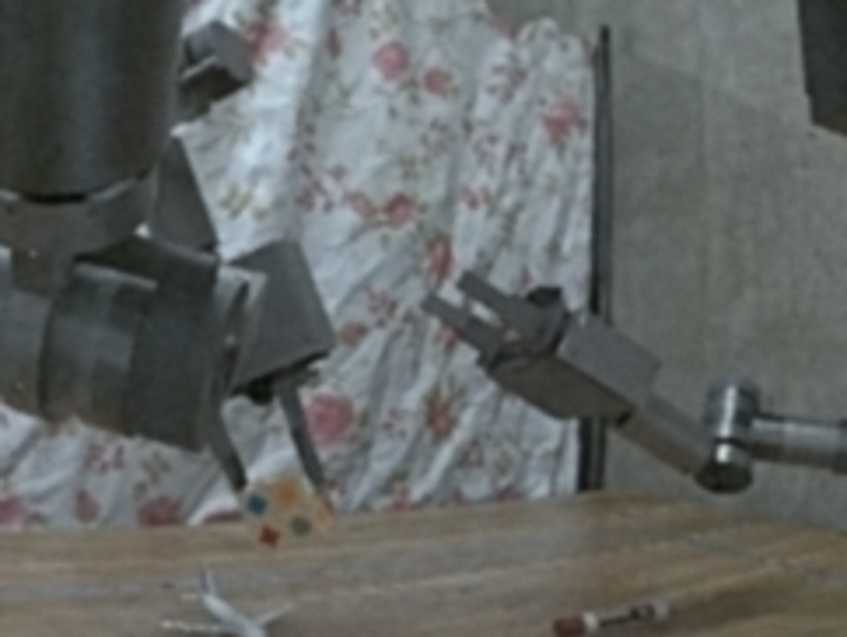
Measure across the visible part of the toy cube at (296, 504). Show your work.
True size ~ 6.2 cm
Endpoints: (248, 524), (328, 492)
Size in pixels = sqrt((328 - 248)**2 + (524 - 492)**2) = 86 px
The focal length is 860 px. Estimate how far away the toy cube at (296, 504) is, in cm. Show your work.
Distance from the camera = focal length * true size / size in pixels = 860 * 6.2 / 86 = 62.0 cm
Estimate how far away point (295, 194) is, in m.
1.202
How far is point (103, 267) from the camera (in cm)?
31.6
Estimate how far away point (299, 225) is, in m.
1.214
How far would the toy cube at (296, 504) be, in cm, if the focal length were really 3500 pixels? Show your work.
Distance from the camera = focal length * true size / size in pixels = 3500 * 6.2 / 86 = 252.3 cm
